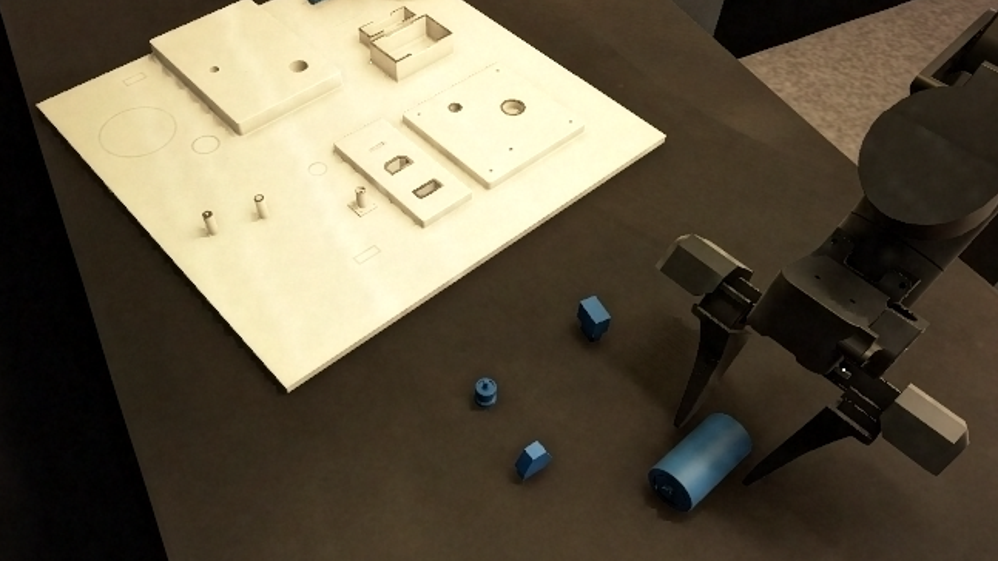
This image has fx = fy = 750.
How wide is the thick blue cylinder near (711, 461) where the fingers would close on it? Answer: Approximately 0.033 m.
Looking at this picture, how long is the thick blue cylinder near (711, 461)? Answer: 0.066 m end to end.
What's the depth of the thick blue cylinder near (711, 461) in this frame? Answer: Around 0.445 m.
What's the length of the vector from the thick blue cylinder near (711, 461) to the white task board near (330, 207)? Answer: My estimate is 0.343 m.
